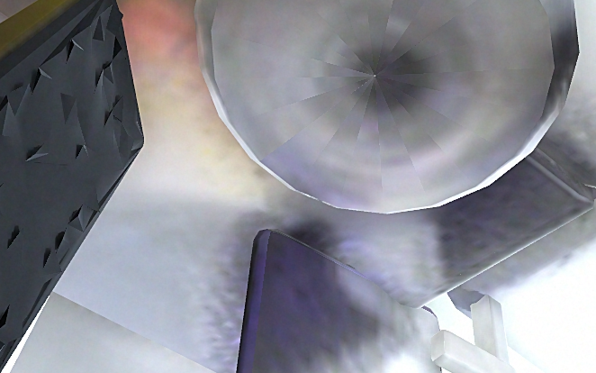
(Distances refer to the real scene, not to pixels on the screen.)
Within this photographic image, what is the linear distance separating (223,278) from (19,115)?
0.295 feet

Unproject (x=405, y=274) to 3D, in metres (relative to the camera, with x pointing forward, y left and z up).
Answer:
(0.145, -0.023, -0.018)

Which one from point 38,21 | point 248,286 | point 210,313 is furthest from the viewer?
point 210,313

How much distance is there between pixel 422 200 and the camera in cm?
9.0

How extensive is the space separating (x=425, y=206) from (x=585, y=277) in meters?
0.082

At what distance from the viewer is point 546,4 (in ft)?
0.233

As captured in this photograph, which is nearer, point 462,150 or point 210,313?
point 462,150

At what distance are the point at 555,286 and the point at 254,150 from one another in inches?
3.83

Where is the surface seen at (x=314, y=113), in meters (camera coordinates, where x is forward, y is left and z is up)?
(0.085, -0.002, 0.009)

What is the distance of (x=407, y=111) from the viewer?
0.270ft

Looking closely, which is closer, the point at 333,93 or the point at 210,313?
the point at 333,93

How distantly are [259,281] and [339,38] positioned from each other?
0.197ft

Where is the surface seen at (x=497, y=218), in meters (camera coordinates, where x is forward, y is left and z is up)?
(0.132, -0.039, -0.006)

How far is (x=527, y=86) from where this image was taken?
0.254 feet

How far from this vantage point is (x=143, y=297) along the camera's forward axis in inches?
6.28

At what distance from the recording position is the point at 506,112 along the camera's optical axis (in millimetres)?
80

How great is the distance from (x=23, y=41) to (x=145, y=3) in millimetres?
40

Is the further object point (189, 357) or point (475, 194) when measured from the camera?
point (189, 357)

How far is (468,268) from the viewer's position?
0.143 m

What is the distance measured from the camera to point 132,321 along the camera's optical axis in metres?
0.166

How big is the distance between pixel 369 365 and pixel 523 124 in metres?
0.074

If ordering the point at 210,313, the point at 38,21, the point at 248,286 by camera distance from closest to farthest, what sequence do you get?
the point at 38,21 < the point at 248,286 < the point at 210,313

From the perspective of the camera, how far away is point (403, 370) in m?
0.146
